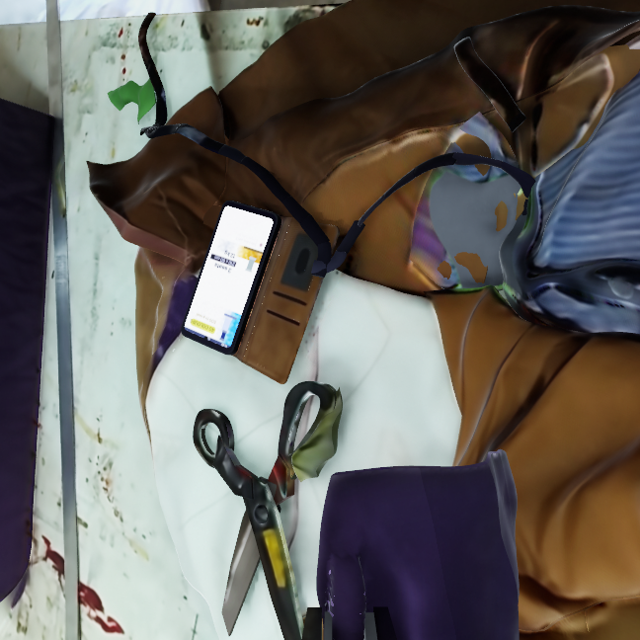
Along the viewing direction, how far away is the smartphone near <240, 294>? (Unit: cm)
54.6 cm
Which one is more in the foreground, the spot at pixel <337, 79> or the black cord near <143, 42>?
The spot at pixel <337, 79>
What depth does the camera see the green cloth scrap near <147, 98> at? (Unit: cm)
66.7 cm
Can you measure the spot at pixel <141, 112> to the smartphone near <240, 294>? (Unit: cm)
31.8 cm
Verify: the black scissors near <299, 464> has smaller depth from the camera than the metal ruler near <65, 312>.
Yes
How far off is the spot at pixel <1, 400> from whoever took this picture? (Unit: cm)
77.1 cm
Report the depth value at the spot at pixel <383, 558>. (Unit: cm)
14.2 cm
